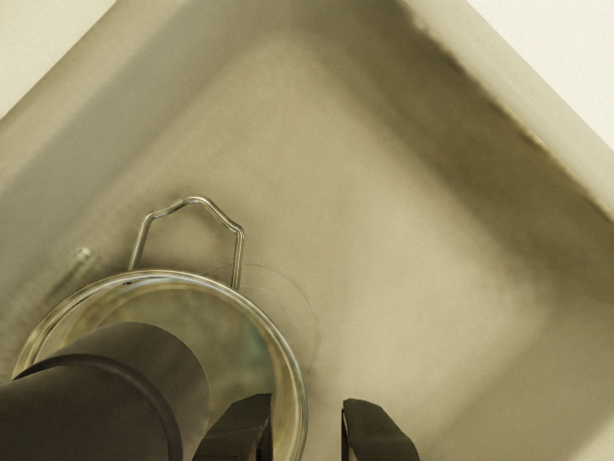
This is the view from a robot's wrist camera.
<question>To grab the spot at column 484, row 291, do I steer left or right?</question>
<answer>right</answer>
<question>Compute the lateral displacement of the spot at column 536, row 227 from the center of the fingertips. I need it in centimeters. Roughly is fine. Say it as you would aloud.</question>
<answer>right by eight centimetres</answer>
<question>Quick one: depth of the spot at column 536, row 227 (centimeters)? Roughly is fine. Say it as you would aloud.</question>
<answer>nineteen centimetres</answer>
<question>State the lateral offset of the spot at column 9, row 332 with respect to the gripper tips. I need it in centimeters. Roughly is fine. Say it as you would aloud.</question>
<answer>left by eleven centimetres</answer>
